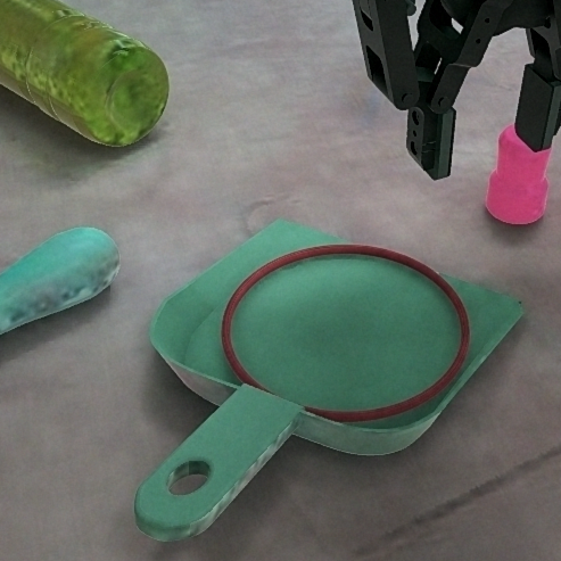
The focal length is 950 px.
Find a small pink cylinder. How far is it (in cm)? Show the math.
Location: (514, 198)
Opposite edges: (494, 170), (548, 181)
Size in the image = sqrt((548 - 494)**2 + (181 - 170)**2) = 55 px
Actual size ~ 3.1 cm
Distance from the camera = focal length * actual size / size in the image = 950 * 3.1 / 55 = 53.5 cm
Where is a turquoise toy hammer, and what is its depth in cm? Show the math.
Location: (57, 270)
Opposite edges: (32, 250), (59, 310)
Size in the image = sqrt((59 - 32)**2 + (310 - 250)**2) = 66 px
Actual size ~ 3.0 cm
Distance from the camera = focal length * actual size / size in the image = 950 * 3.0 / 66 = 43.2 cm
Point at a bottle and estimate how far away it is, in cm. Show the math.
Location: (55, 72)
Opposite edges: (39, 106), (86, 15)
Size in the image = sqrt((86 - 39)**2 + (106 - 15)**2) = 102 px
Actual size ~ 5.7 cm
Distance from the camera = focal length * actual size / size in the image = 950 * 5.7 / 102 = 53.1 cm
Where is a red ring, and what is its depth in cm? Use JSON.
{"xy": [394, 255], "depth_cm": 48.1}
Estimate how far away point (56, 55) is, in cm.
51.4
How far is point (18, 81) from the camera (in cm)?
53.5
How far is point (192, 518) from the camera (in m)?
0.326
